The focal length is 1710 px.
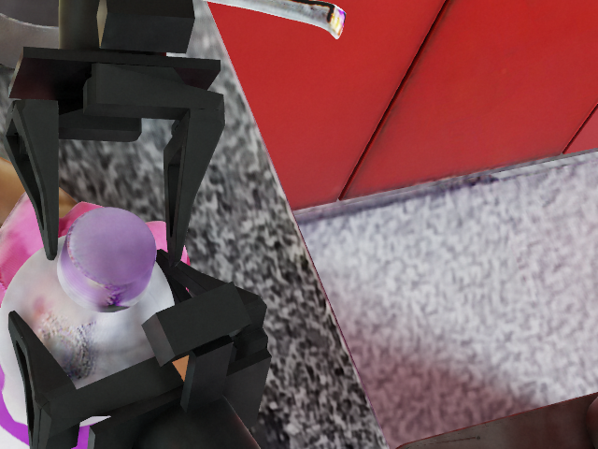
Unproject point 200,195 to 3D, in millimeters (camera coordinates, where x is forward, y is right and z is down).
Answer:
(1471, -85, -24)

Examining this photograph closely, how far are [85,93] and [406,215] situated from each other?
1.58 metres

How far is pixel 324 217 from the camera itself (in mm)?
2396

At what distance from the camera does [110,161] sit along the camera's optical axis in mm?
1465

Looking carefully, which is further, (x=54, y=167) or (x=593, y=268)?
(x=593, y=268)

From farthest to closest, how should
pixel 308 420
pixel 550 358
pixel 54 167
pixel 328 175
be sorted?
pixel 550 358, pixel 328 175, pixel 308 420, pixel 54 167

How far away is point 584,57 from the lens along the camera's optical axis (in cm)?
219.8

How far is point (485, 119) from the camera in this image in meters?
2.25

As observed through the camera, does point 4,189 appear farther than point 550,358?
No

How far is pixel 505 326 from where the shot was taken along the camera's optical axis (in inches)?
93.85

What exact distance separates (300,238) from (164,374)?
62.6cm

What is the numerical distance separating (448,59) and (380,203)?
16.05 inches

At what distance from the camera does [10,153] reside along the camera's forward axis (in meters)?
0.90

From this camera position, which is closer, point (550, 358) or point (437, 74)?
point (437, 74)

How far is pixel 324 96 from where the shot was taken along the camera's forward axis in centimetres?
203.6

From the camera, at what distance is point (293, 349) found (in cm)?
142.0

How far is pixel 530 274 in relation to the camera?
2.44 m

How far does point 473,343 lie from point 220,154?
3.087 ft

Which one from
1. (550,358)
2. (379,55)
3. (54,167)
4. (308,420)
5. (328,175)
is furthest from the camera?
(550,358)

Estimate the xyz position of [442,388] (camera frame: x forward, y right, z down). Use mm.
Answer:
(2310, 193, 221)

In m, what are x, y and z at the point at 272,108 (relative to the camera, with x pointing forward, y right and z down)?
(2.016, -0.031, -0.136)

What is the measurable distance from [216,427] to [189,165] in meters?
0.14

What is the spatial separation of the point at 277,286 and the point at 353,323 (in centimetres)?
88.7
